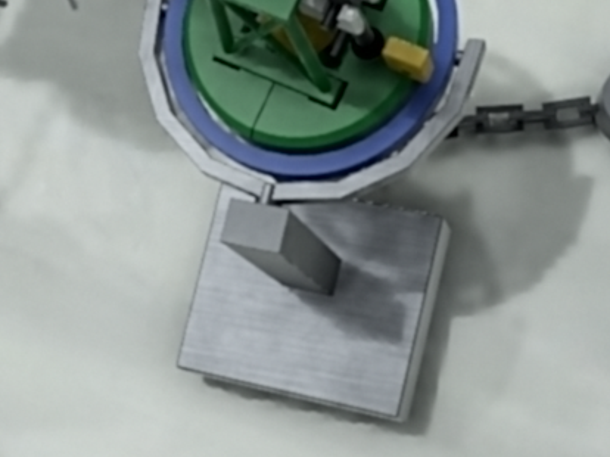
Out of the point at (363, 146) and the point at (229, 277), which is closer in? point at (363, 146)
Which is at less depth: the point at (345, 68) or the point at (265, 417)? point at (345, 68)
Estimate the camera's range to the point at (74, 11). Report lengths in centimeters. 64.9
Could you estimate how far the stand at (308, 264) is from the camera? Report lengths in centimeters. 51.7
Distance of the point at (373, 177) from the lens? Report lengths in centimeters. 48.0
